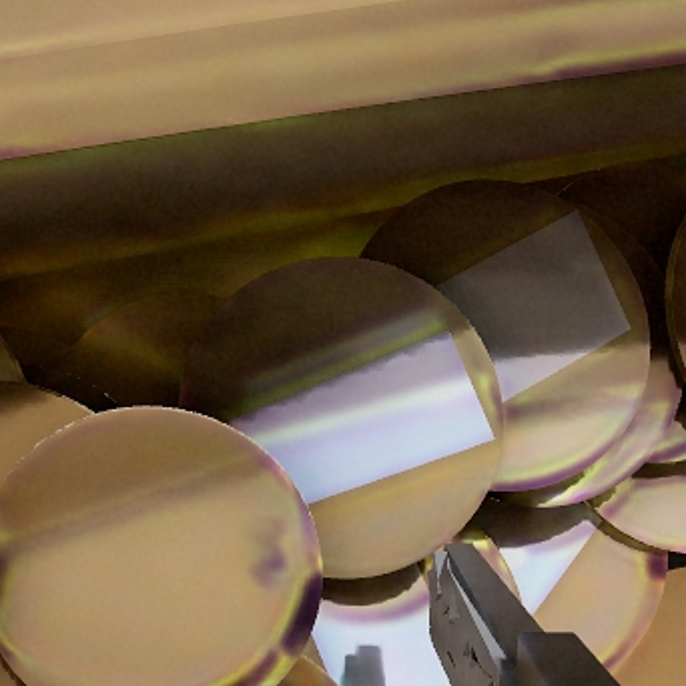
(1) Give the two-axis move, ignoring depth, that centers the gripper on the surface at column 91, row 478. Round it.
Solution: Left: 0.02 metres, up: 0.02 metres.
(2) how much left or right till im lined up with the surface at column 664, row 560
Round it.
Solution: Right: 0.09 metres.
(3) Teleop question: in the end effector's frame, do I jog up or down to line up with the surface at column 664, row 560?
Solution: Down.
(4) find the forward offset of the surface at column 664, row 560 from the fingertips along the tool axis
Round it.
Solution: 0.04 metres.
